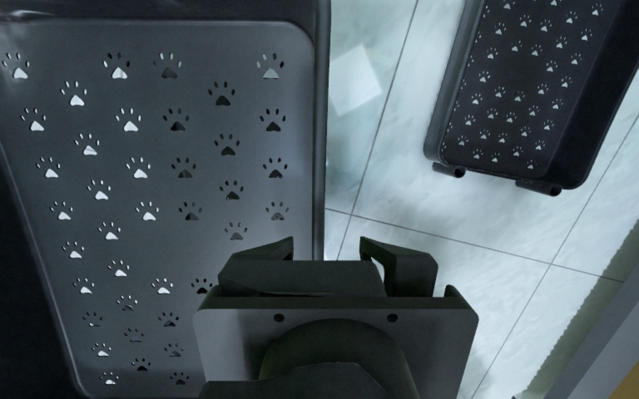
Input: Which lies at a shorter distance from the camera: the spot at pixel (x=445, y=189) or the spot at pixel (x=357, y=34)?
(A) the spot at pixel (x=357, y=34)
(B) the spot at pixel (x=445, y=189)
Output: A
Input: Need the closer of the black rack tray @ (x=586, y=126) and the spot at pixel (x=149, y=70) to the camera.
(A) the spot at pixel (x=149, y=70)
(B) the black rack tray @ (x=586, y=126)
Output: A
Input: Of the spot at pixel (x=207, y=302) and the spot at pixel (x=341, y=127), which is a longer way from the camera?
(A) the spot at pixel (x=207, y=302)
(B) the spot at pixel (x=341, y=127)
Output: B
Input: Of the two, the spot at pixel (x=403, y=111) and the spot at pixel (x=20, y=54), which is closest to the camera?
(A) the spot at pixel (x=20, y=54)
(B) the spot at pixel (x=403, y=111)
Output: A
